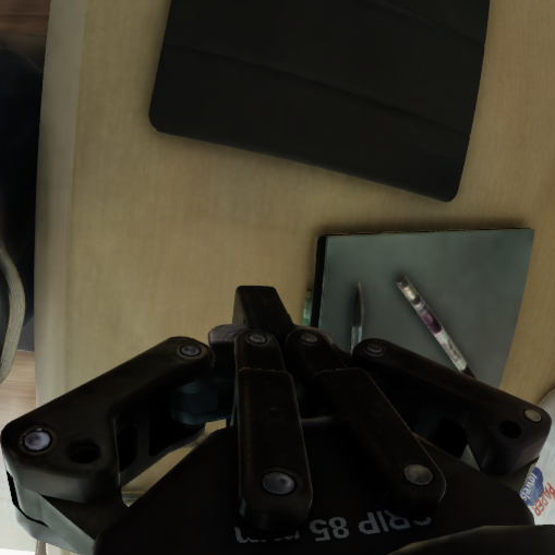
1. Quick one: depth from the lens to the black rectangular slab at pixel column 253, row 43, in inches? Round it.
11 in
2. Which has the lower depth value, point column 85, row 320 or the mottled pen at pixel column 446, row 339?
point column 85, row 320
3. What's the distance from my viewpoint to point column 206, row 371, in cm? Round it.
11 cm
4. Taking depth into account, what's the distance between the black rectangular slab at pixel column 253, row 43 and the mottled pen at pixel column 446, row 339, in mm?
284 mm
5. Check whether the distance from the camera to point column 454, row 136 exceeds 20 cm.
yes
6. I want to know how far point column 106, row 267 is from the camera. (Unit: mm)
318 mm
